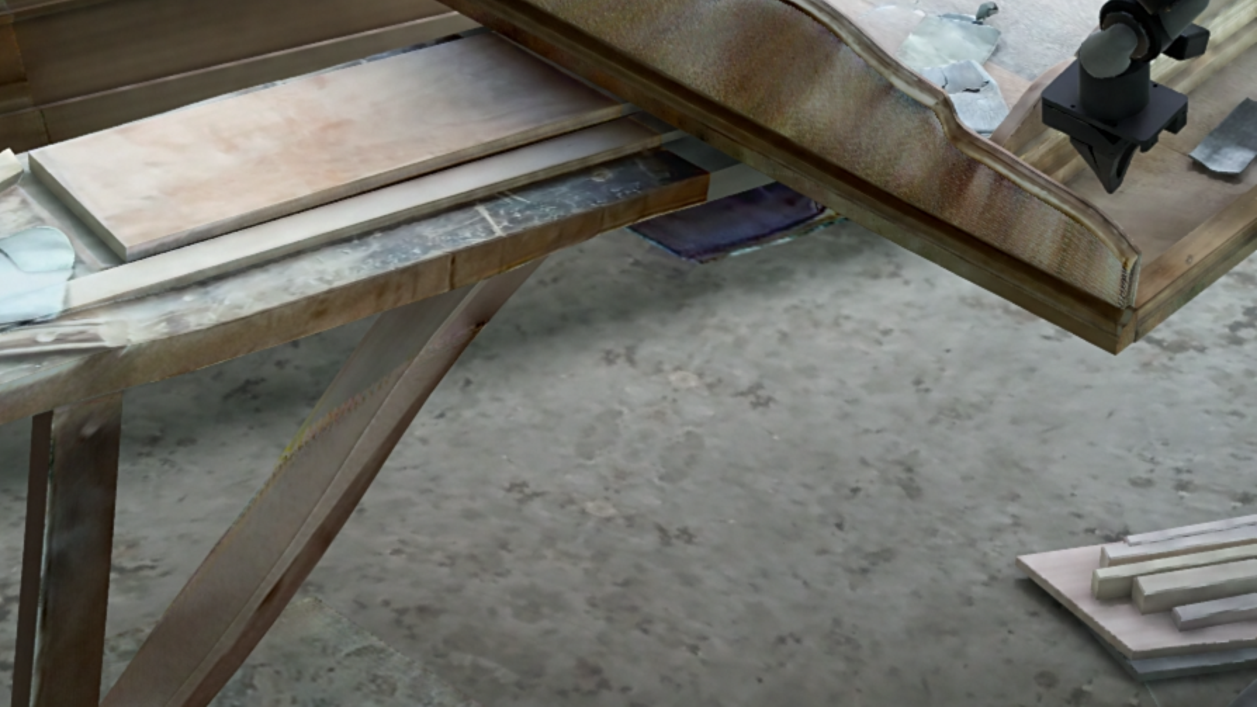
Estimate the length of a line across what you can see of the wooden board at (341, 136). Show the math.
Physical size ≈ 46.8 cm
Edges: (70, 208), (577, 75)
Size in the image = √((577 - 70)² + (208 - 75)²) = 524 px
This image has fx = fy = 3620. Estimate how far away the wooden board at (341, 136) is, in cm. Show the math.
Distance from the camera = focal length · physical size / size in the image = 3620 · 46.8 / 524 = 323.3 cm
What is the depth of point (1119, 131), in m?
2.864
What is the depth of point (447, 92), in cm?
313.7
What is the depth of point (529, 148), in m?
3.093
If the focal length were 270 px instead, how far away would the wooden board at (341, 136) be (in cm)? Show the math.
Distance from the camera = focal length · physical size / size in the image = 270 · 46.8 / 524 = 24.1 cm
